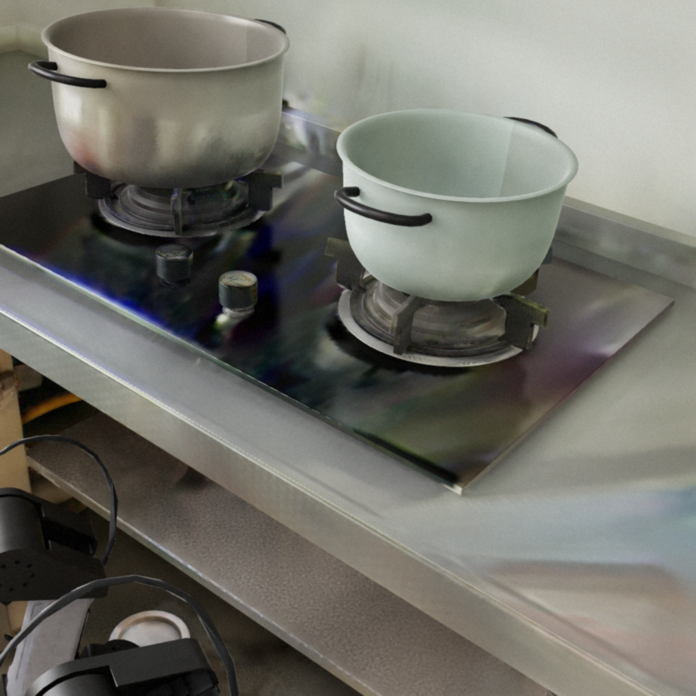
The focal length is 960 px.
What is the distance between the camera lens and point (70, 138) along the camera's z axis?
108.9 cm

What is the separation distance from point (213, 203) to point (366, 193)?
343 mm

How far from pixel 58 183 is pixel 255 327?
0.445m

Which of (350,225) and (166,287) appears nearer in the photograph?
(350,225)

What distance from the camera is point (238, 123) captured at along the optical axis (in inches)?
42.04

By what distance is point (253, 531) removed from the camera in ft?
4.102

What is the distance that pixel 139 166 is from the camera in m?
1.062

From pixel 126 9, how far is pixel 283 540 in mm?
702

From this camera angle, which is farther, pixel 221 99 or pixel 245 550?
pixel 245 550

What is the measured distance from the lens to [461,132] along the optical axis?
3.366ft

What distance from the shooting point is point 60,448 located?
4.503 ft

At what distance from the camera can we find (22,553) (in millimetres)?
867

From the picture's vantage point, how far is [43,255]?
1083 mm

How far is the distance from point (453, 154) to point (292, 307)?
241 millimetres

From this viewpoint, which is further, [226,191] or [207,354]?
[226,191]

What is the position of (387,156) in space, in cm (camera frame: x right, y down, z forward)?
(4.2, -20.3, 102.0)

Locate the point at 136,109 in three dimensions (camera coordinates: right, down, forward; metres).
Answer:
(-0.225, -0.254, 1.024)
